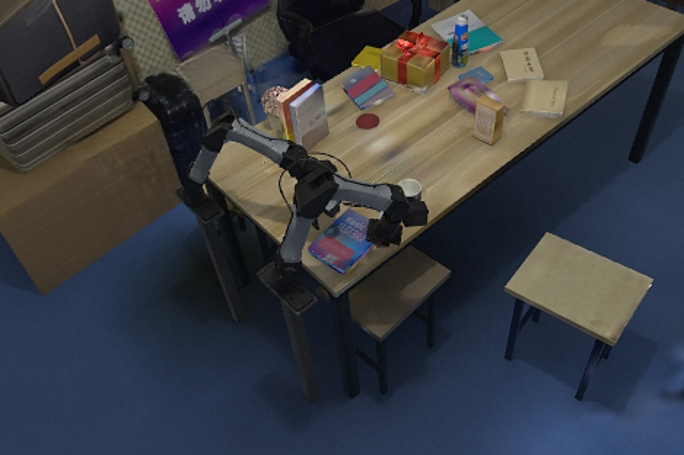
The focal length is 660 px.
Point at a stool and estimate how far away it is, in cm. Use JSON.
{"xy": [585, 279], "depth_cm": 223.0}
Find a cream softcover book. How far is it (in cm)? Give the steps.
Position in the image: (528, 69)
Endpoints: (503, 67), (539, 63)
Size in pixels = √((539 − 503)² + (67 − 63)²) = 36 px
True size ≈ 13.7 cm
Distance = focal length × true size / size in pixels = 660 × 13.7 / 36 = 251.2 cm
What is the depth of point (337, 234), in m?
2.105
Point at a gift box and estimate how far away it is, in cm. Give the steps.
Position in the image: (410, 57)
Endpoints: (385, 49), (446, 72)
Size in pixels = √((446 − 385)² + (72 − 49)²) = 65 px
True size ≈ 26.3 cm
Distance = focal length × true size / size in pixels = 660 × 26.3 / 65 = 267.0 cm
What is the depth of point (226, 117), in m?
1.994
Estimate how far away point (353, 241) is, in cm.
207.6
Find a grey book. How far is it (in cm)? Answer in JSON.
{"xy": [312, 133], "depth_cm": 239.8}
